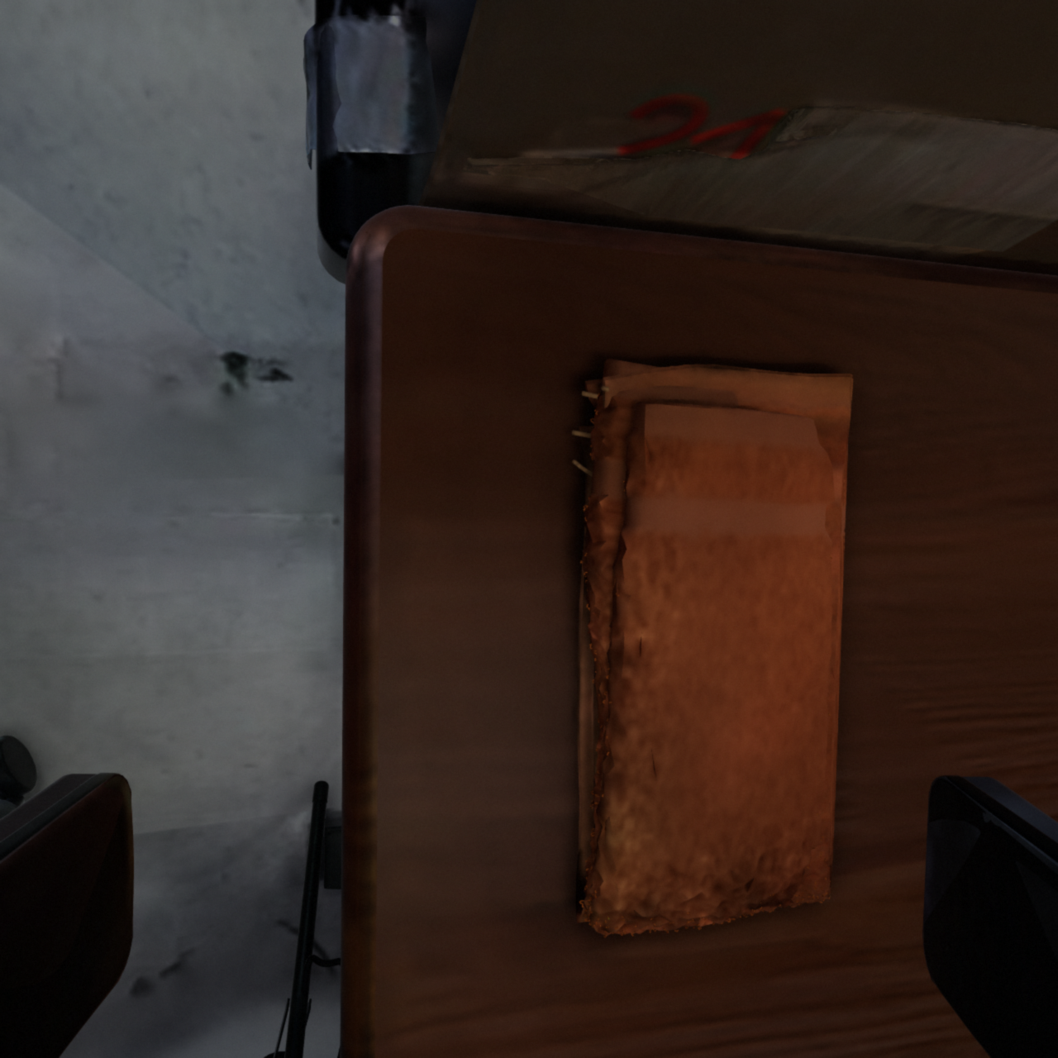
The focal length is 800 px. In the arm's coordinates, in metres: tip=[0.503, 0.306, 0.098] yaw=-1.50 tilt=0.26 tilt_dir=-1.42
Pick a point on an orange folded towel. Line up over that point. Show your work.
Orange folded towel: at (662, 598)
Going straight down, the gripper lands at: (407, 629)
Gap right in the image: about 0.070 m
Gap up in the image: about 0.009 m
Image right, in the arm's axes = (cos(yaw), sin(yaw)) = (cos(-1.50), sin(-1.50)) = (0.071, -0.997)
Image up, in the arm's axes = (-sin(yaw), cos(yaw)) = (0.997, 0.071)
Move = gap right * image right + gap up * image up = 0.070 * (0.071, -0.997) + 0.009 * (0.997, 0.071) = (0.014, -0.069) m
Goal = tip + move = (0.503, 0.306) + (0.014, -0.069) = (0.517, 0.237) m
Distance to move = sqrt(0.014^2 + (-0.069)^2) = 0.070 m
Lined up to begin with (within 0.02 m)? 0.070 >= 0.02, so no
